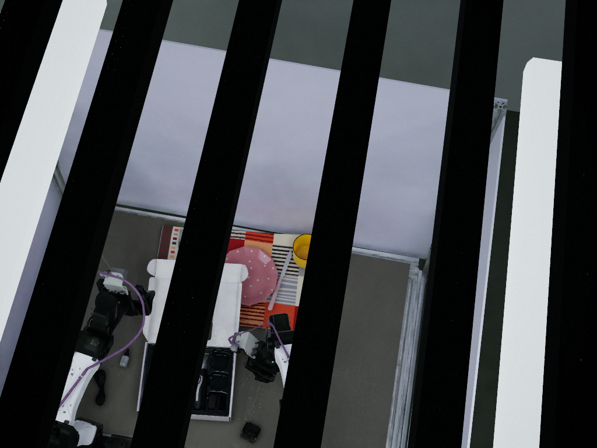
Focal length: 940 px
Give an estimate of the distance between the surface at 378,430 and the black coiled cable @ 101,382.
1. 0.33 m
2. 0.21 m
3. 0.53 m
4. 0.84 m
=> 4
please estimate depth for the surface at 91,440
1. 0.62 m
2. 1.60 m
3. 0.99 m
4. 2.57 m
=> 4
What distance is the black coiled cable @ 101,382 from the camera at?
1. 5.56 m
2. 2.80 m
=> 2
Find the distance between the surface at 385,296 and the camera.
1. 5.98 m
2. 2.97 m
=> 2
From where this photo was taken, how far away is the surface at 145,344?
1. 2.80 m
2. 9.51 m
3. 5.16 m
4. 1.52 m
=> 1
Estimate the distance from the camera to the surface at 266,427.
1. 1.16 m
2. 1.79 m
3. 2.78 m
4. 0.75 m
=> 3
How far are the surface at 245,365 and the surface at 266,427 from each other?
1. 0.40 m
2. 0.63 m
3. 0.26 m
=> 3
